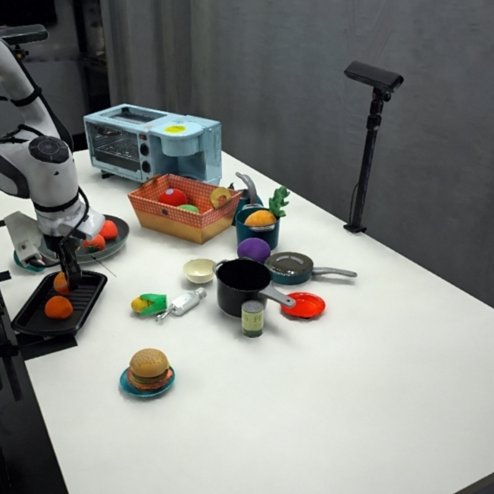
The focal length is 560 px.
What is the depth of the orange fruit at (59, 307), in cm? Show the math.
Actual span ≈ 5.5 cm
Edge pixels: (45, 307), (71, 307)
Span in the image = 71 - 45 = 26 px
Distance from the camera = focal length × actual span / span in the image = 560 × 5.5 / 26 = 118.5 cm
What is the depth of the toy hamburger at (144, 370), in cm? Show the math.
Actual span ≈ 8.0 cm
Edge pixels: (127, 378), (168, 361)
Span in the image = √((168 - 127)² + (378 - 361)²) = 44 px
Distance from the camera = focal length × actual span / span in the image = 560 × 8.0 / 44 = 101.8 cm
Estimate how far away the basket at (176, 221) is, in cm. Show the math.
Actual span ≈ 29.4 cm
Edge pixels: (127, 194), (232, 220)
Span in the image = √((232 - 127)² + (220 - 194)²) = 108 px
Distance from the camera = focal length × actual span / span in the image = 560 × 29.4 / 108 = 152.4 cm
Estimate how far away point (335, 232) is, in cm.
150.6
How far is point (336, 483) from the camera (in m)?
0.82
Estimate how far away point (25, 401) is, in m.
2.12
